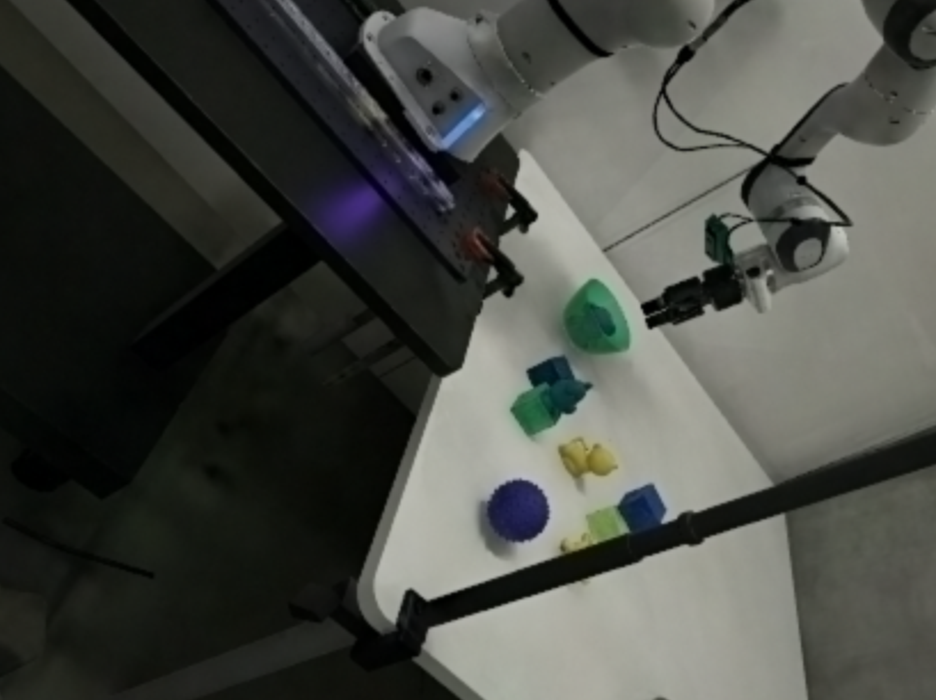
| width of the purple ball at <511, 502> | 0.08 m |
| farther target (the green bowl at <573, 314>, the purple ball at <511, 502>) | The green bowl |
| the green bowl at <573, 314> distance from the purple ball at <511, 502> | 0.55 m |
